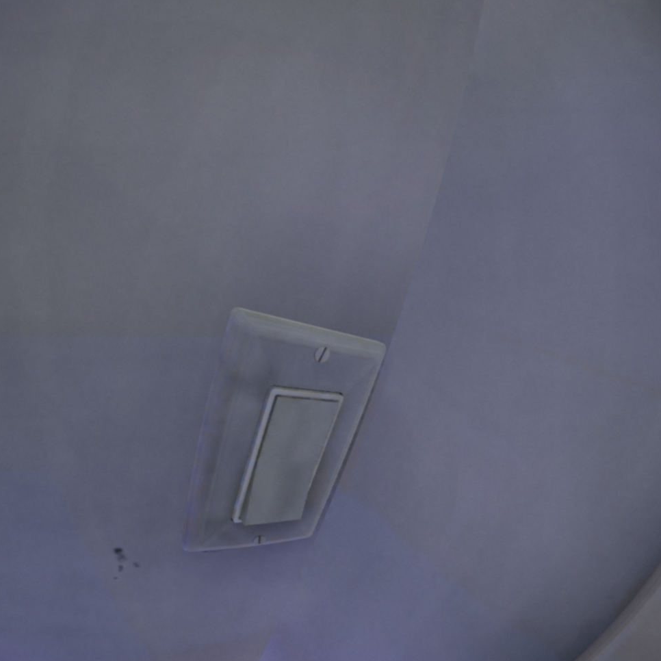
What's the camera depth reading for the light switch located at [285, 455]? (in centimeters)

Looking through the camera, the light switch located at [285, 455] is about 12.5 cm away.

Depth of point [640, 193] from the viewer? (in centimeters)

From the viewpoint of this photo, point [640, 193] is 7.3 cm away.

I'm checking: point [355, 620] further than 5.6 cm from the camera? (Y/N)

Y

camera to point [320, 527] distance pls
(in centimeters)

Along the camera's viewing axis, point [320, 527] is 16.8 cm out.

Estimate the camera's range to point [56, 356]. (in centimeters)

In this image, the depth of point [56, 356] is roughly 7.9 cm.

